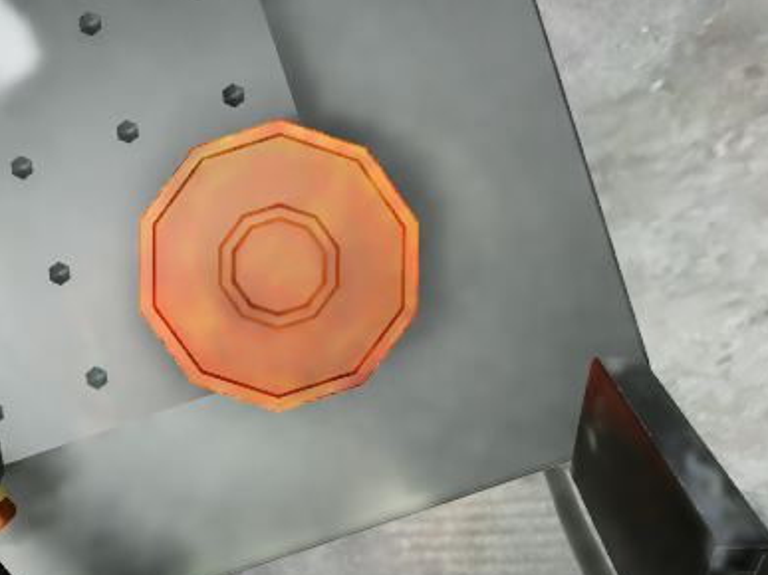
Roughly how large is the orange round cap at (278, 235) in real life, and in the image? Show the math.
Physical span ≈ 6.4 cm
Edges: (278, 118), (278, 410)
Span in pixels = 410 − 118 = 292 px
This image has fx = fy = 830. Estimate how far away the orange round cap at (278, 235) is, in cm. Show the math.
Distance = focal length × physical span ÷ span in pixels = 830 × 6.4 ÷ 292 = 18.2 cm
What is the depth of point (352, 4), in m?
0.201
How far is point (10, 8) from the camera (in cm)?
18.7
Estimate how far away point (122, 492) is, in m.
0.207
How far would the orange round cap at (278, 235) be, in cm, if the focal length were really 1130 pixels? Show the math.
Distance = focal length × physical span ÷ span in pixels = 1130 × 6.4 ÷ 292 = 24.8 cm
